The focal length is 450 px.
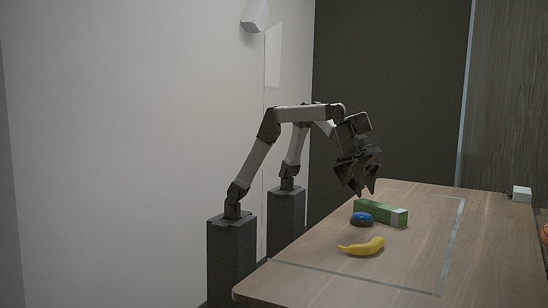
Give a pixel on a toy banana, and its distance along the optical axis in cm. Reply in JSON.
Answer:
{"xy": [371, 244], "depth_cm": 137.4}

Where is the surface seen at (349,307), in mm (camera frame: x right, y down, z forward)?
(179, 364, 1066)

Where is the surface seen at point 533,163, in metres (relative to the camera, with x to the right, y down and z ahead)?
(1.625, 0.062, 2.815)

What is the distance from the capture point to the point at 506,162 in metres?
2.99

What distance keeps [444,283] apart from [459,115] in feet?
7.70

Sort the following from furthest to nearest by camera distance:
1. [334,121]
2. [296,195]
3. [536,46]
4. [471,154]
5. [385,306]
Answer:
[471,154] > [536,46] > [296,195] > [334,121] > [385,306]

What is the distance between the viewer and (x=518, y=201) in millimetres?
2003

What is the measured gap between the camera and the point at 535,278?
1.24m

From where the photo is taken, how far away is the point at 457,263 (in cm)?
132.7

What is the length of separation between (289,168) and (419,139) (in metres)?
1.72

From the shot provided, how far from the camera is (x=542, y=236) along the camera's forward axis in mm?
1552

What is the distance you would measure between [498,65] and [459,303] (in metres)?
2.38

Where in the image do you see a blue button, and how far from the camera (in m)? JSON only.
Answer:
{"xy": [363, 218], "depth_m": 1.631}

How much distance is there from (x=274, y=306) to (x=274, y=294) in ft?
0.14

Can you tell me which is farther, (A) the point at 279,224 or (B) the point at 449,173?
(B) the point at 449,173

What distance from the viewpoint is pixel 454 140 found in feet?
10.89

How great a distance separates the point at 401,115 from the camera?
11.367ft

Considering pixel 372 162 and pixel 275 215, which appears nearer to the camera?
pixel 372 162

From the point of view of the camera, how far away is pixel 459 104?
326.6 cm
